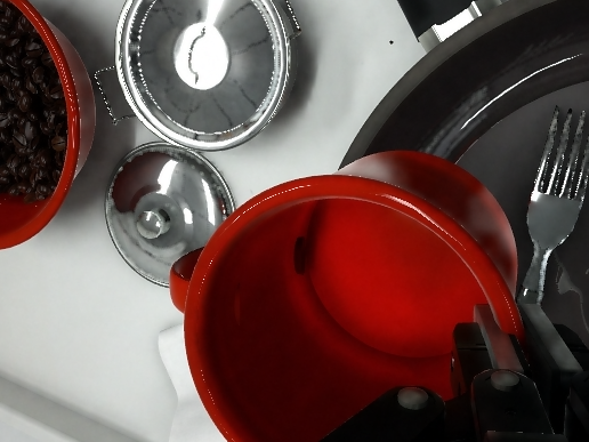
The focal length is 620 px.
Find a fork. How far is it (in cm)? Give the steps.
Pixel: (557, 213)
Edges: (528, 201), (579, 214)
Size in pixels = √((579 - 528)² + (214 - 201)²) = 53 px
True size ≈ 2.4 cm
Distance = focal length · true size / size in pixels = 620 · 2.4 / 53 = 28.1 cm
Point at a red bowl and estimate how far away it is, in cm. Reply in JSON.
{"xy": [6, 225], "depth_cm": 37.2}
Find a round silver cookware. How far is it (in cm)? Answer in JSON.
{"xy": [202, 66], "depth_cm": 31.9}
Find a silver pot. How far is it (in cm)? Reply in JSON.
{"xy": [122, 14], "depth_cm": 33.1}
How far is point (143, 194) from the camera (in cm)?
37.6
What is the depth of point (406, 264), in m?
0.228
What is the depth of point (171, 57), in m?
0.324
